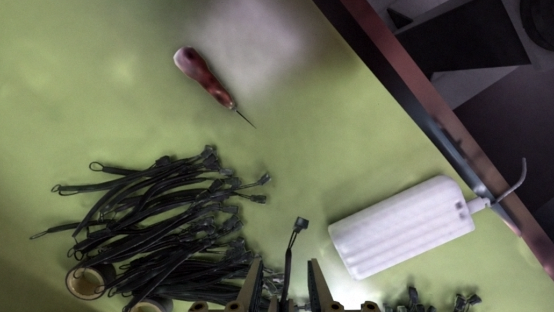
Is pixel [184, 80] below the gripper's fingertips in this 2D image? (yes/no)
No.
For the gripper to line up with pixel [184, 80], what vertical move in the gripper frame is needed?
Roughly 16.7 cm up.
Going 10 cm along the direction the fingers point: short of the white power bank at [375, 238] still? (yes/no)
No
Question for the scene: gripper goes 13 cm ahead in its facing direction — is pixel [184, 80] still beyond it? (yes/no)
No
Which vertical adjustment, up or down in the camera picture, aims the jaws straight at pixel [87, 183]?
I'd say up.
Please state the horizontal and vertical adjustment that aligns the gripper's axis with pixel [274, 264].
You'd move 1.5 cm left and 5.4 cm down.
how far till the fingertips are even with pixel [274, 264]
Pixel [274, 264]: 12.1 cm.
